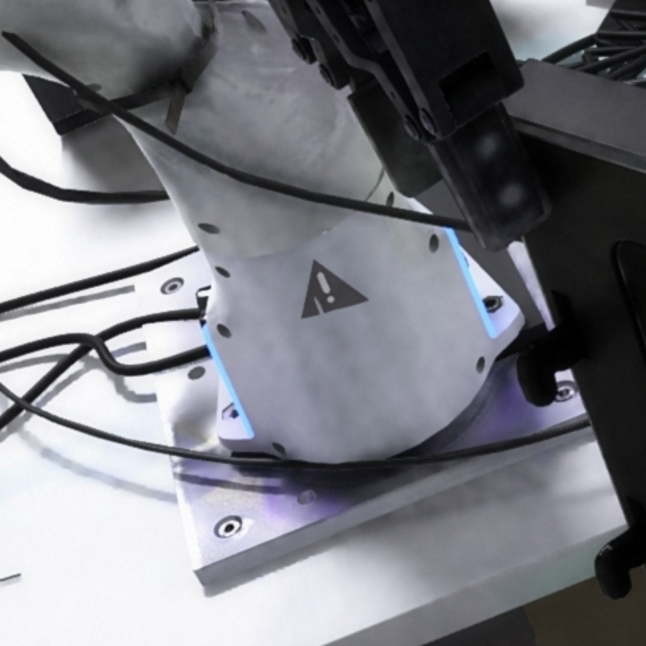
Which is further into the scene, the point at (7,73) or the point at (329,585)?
The point at (7,73).
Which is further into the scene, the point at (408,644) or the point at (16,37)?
The point at (408,644).
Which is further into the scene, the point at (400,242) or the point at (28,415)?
The point at (28,415).
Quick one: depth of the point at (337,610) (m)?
About 0.95 meters.
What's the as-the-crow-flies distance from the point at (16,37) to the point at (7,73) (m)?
About 0.78 meters.
